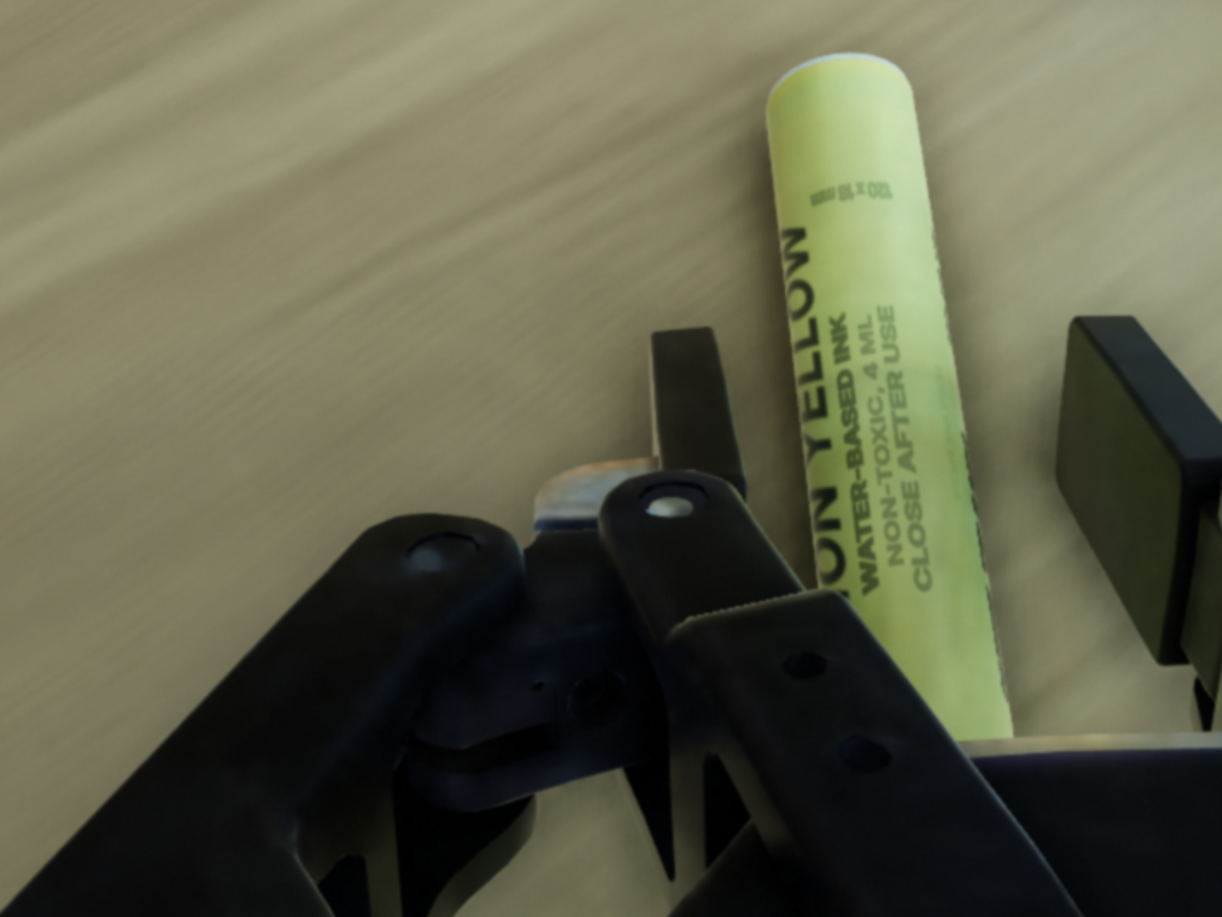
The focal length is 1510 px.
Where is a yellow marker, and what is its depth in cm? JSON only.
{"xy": [831, 147], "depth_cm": 17.5}
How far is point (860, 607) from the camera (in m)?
0.151
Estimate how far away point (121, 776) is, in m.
0.159
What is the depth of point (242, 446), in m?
0.177
